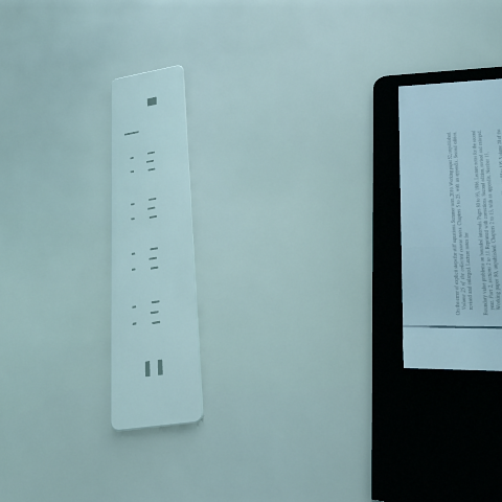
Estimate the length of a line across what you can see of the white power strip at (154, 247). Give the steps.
Actual span ≈ 6.4 cm
Edges: (111, 250), (194, 246)
Span in pixels = √((194 − 111)² + (250 − 246)²) = 83 px
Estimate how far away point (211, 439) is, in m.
0.46
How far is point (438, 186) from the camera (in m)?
0.48
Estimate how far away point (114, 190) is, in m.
0.56
